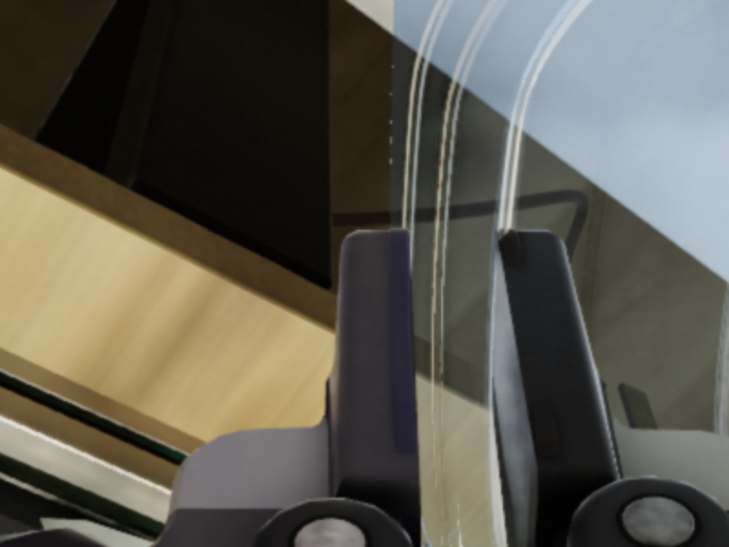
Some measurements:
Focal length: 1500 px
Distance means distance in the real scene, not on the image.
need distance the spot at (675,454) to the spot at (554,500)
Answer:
about 1.2 centimeters
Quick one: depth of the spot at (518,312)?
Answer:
about 12.8 centimeters
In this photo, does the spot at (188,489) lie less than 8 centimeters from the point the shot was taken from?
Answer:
no
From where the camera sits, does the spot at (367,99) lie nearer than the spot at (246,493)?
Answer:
no
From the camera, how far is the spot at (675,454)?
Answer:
about 11.6 centimeters
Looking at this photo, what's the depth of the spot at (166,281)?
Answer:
about 52.4 centimeters
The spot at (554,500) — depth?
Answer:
about 11.0 centimeters
